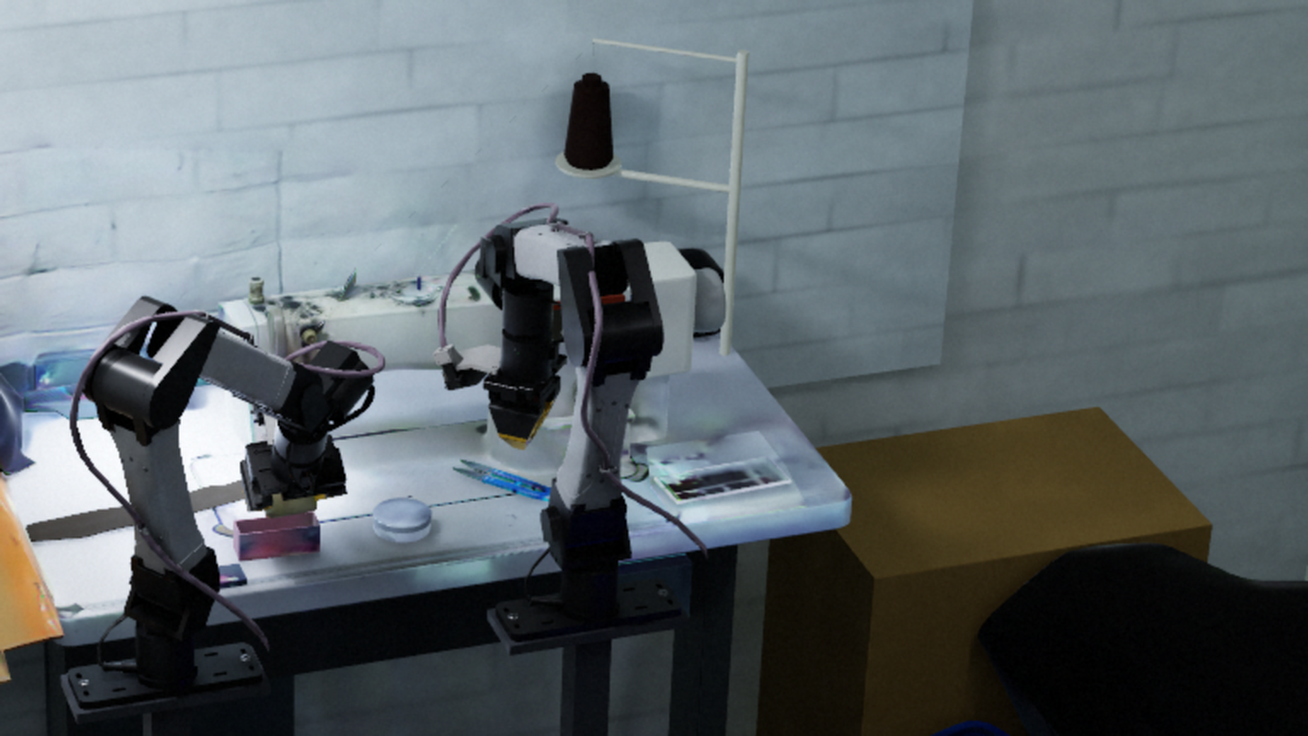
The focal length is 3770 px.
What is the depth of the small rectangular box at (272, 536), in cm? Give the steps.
Actual span ≈ 9.8 cm
Edge pixels: (233, 541), (319, 531)
Span in pixels = √((319 - 233)² + (541 - 531)²) = 87 px
Distance from the camera = focal length × actual span / span in pixels = 3770 × 9.8 / 87 = 424.7 cm
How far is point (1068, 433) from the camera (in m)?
4.933
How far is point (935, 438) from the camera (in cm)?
490.4
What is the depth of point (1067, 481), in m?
4.821
